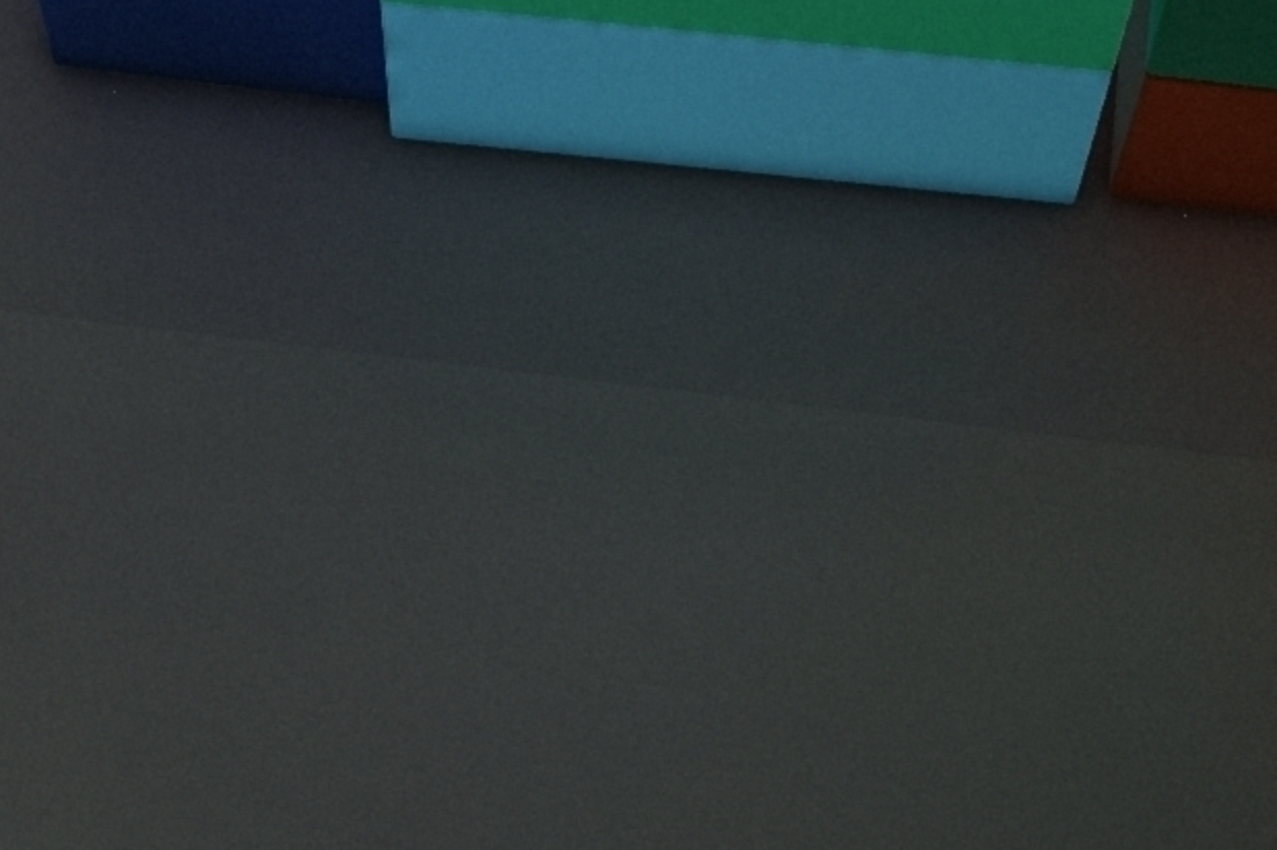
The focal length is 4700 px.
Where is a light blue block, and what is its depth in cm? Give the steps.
Pixel: (529, 79)
Endpoints: (386, 67), (1092, 137)
Span in the image = sqrt((1092 - 386)**2 + (137 - 67)**2) = 709 px
Physical span ~ 28.0 cm
Depth = focal length * physical span / span in the image = 4700 * 28.0 / 709 = 185.6 cm
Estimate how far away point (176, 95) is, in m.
1.942
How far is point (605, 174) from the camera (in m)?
1.925
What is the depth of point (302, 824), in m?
1.819
